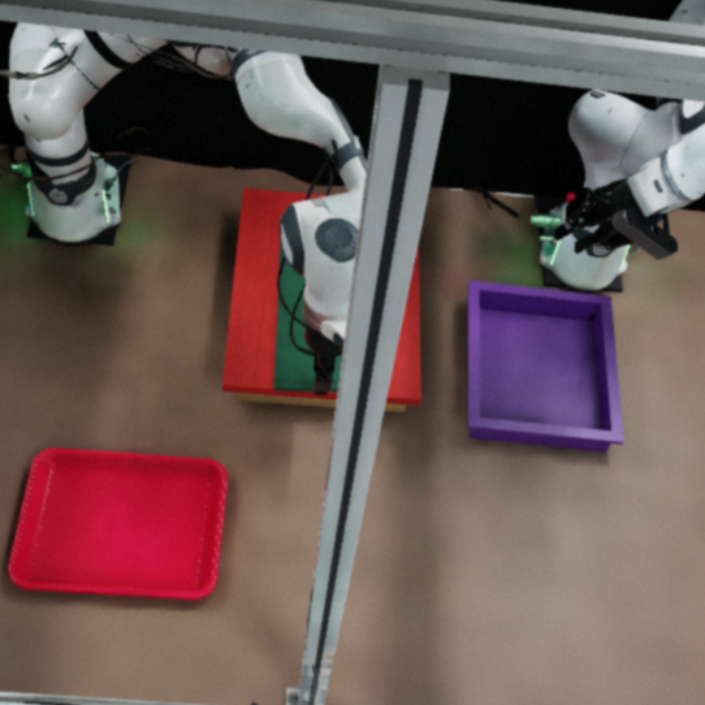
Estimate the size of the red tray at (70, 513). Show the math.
Actual span ≈ 33.7 cm
Opposite edges: (19, 517), (222, 532)
Span in the image = sqrt((222 - 19)^2 + (532 - 517)^2) = 204 px
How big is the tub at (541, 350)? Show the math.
Actual span ≈ 29.5 cm
Opposite edges: (467, 363), (617, 369)
Span in the image = sqrt((617 - 467)^2 + (369 - 363)^2) = 150 px
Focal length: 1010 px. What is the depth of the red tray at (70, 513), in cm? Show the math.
Depth = focal length * actual span / span in the image = 1010 * 33.7 / 204 = 166.8 cm
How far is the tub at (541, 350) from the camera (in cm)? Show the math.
Depth = focal length * actual span / span in the image = 1010 * 29.5 / 150 = 198.6 cm
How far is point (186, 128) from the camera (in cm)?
208.6
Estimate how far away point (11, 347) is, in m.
1.883
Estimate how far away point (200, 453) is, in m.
1.814
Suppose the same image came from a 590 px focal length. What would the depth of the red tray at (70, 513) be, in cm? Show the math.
Depth = focal length * actual span / span in the image = 590 * 33.7 / 204 = 97.5 cm
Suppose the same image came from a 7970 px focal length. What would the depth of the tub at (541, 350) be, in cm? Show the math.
Depth = focal length * actual span / span in the image = 7970 * 29.5 / 150 = 1567.4 cm
